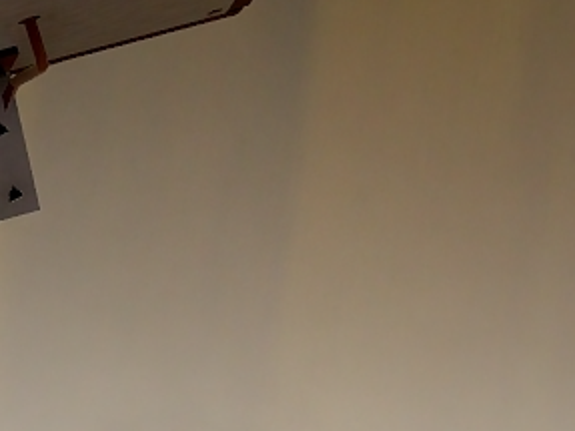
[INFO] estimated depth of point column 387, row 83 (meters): 1.4
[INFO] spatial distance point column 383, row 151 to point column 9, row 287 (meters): 0.1
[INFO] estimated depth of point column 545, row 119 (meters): 1.4
